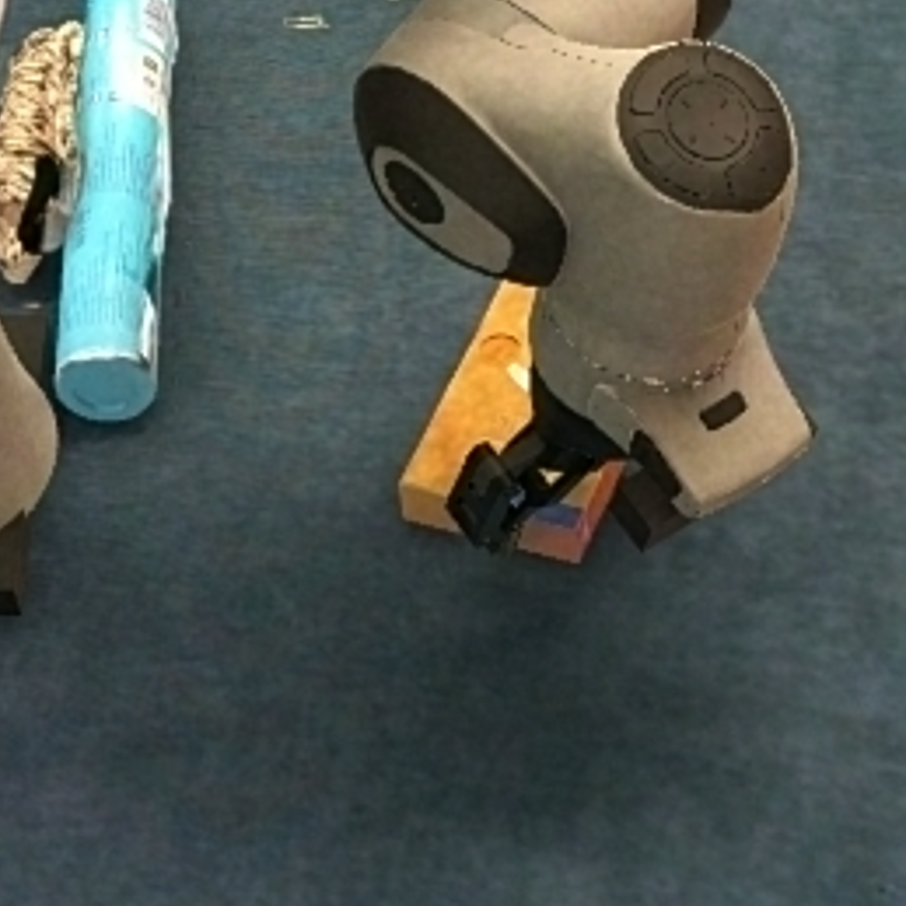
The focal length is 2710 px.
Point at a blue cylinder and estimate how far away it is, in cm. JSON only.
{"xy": [96, 274], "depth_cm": 136.1}
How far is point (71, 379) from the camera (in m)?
1.341
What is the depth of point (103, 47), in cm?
146.2
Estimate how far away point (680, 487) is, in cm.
111.7
